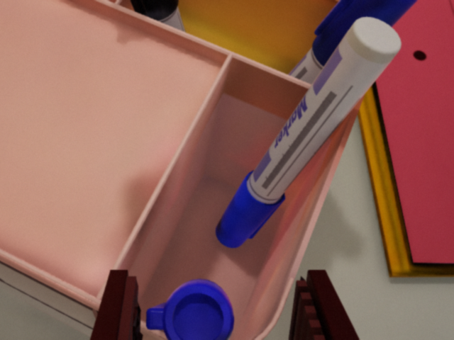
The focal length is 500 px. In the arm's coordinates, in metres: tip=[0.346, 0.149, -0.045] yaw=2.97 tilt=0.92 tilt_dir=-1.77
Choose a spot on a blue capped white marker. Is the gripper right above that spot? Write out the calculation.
Blue capped white marker: pixel (340, 91)
Spot straight below the gripper: (213, 314)
Offset right in the image ≈ 0.039 m
Offset up in the image ≈ 0.064 m
Image right, in the arm's axes = (cos(yaw), sin(yaw)) = (cos(2.97), sin(2.97)) = (-0.985, 0.171)
Image up, in the arm's axes = (-sin(yaw), cos(yaw)) = (-0.171, -0.985)
Move = offset right × image right + offset up × image up = 0.039 × (-0.985, 0.171) + 0.064 × (-0.171, -0.985) = (-0.049, -0.056) m
Target = tip + move = (0.346, 0.149) + (-0.049, -0.056) = (0.297, 0.093) m
Length of the move = √((-0.049)² + (-0.056)²) = 0.074 m
Lined up (within 0.02 m)? 0.074 ≥ 0.02, so no
